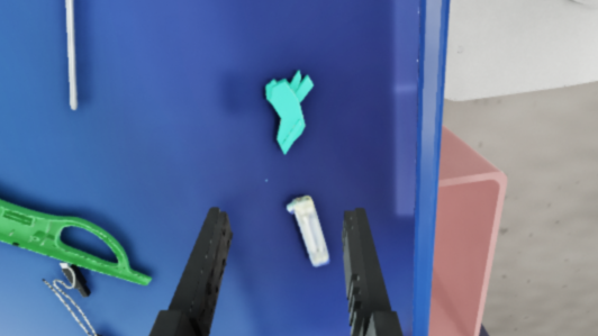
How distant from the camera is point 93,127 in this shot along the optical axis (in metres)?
0.19

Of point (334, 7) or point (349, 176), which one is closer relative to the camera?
point (334, 7)

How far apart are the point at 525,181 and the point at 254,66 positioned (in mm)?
1287

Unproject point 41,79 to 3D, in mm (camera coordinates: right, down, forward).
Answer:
(-144, -50, 177)

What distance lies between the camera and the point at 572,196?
1.16m

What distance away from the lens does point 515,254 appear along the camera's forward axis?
1.30m

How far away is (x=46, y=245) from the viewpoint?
23.0 cm

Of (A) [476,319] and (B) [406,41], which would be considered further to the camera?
(A) [476,319]

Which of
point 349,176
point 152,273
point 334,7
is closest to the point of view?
point 334,7

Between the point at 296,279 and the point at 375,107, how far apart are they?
0.506ft

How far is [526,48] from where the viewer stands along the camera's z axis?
1.945 ft

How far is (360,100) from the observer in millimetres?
187

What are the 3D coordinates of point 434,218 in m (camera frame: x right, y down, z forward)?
(0.110, 0.041, 0.249)

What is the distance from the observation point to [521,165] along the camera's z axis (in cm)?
108.9

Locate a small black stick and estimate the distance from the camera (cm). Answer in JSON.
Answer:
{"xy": [79, 279], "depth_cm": 24.3}

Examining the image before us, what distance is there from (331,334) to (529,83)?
0.65 meters

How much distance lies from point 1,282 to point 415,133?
328 millimetres

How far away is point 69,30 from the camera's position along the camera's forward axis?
6.23 inches
